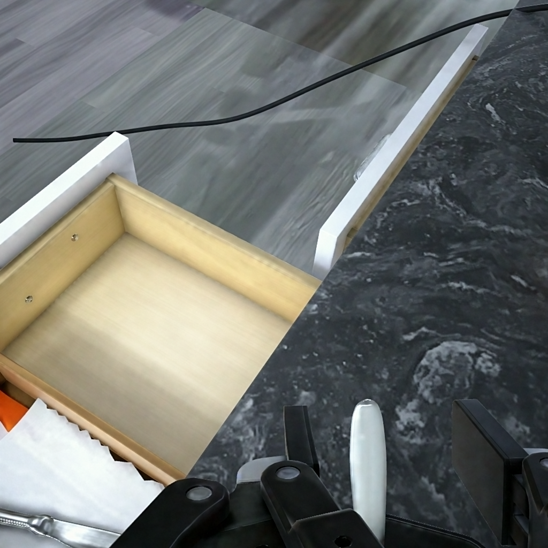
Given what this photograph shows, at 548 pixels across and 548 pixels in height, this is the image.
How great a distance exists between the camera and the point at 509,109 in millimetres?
560

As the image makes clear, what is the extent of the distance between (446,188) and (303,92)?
0.380m

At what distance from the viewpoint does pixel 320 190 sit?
167.9cm

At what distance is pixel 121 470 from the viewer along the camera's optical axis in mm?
461

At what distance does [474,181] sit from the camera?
1.626 feet

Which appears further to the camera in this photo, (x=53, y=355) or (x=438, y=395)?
(x=53, y=355)

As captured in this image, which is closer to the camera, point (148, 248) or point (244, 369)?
point (244, 369)

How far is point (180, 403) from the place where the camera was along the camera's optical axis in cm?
51.6

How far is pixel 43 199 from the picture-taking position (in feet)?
1.711

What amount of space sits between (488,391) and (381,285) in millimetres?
106

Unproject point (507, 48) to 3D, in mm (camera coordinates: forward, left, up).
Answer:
(624, -263, 254)

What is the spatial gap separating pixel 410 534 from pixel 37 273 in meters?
0.426

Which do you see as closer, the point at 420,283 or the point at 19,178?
the point at 420,283

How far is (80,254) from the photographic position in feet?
1.886

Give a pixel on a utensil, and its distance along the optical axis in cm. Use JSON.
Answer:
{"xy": [374, 477], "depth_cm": 21.4}

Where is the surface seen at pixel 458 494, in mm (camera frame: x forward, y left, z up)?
(336, -112, -133)

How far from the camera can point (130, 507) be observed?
1.473 feet

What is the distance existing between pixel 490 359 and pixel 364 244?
0.128 metres
